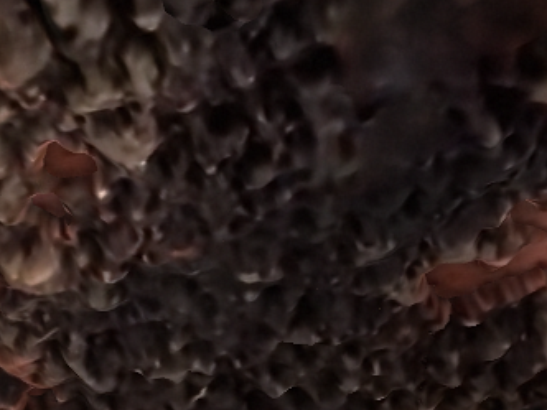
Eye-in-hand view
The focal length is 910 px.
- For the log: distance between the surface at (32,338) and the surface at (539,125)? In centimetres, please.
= 13.6
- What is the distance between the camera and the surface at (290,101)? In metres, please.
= 0.202
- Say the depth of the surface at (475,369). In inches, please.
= 9.7
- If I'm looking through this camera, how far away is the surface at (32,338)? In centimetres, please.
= 23.4
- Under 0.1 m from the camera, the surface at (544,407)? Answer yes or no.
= No
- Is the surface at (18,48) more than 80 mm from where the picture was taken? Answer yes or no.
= Yes
